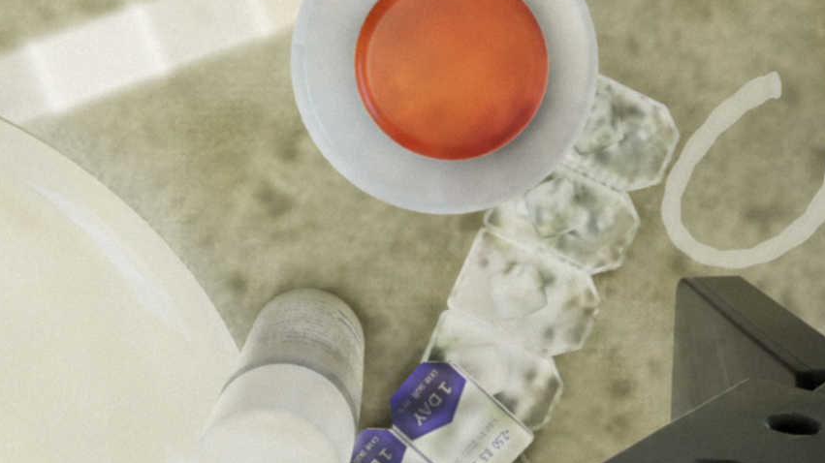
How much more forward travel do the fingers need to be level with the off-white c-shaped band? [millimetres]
205

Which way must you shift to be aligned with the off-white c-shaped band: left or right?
right

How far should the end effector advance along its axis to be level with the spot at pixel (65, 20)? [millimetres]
217

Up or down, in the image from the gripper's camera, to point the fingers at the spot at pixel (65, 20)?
up

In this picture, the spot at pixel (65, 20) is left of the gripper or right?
left

